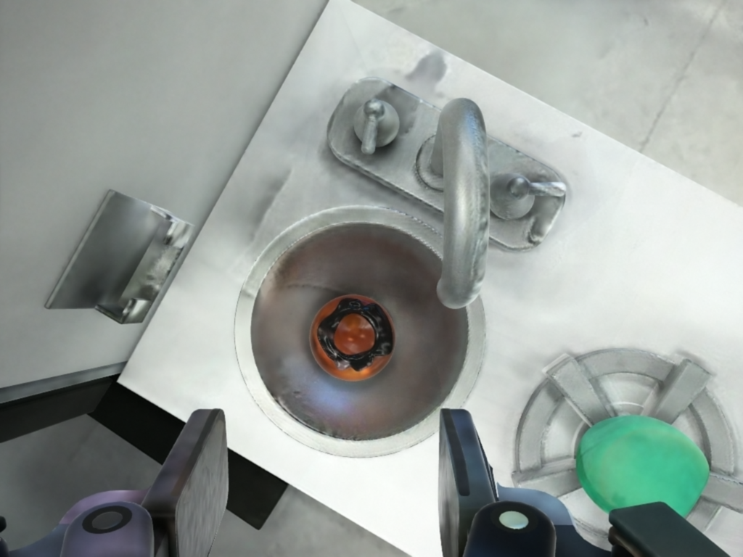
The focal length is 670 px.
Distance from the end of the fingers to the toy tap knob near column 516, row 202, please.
about 27.6 cm

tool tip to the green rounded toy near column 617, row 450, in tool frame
right by 14.2 cm; down by 11.1 cm; forward by 19.9 cm

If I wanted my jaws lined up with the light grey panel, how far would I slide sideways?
left by 16.3 cm

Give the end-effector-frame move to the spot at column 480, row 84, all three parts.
right by 8.0 cm; up by 8.3 cm; forward by 32.9 cm

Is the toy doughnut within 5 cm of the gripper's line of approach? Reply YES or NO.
NO

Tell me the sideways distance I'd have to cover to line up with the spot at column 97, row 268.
left by 12.8 cm

